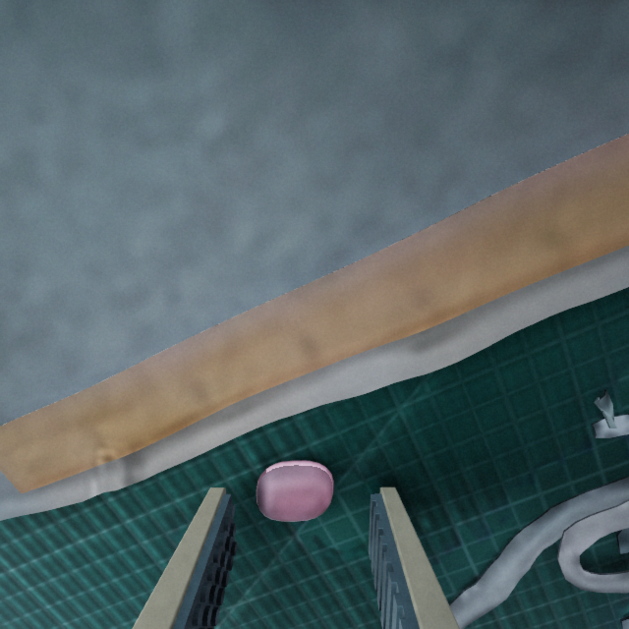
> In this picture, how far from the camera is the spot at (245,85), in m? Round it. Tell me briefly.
From the viewpoint of this photo, the spot at (245,85) is 0.06m away.
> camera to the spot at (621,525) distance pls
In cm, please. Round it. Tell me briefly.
Measured from the camera, the spot at (621,525) is 10cm away.
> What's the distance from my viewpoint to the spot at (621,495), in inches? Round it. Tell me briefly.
Relative to the camera, the spot at (621,495) sits at a depth of 4in.
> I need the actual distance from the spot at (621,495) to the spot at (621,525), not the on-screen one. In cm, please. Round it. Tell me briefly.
The distance of the spot at (621,495) from the spot at (621,525) is about 1cm.
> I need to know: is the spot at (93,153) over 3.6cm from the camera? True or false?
true
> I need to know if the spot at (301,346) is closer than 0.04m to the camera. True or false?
false
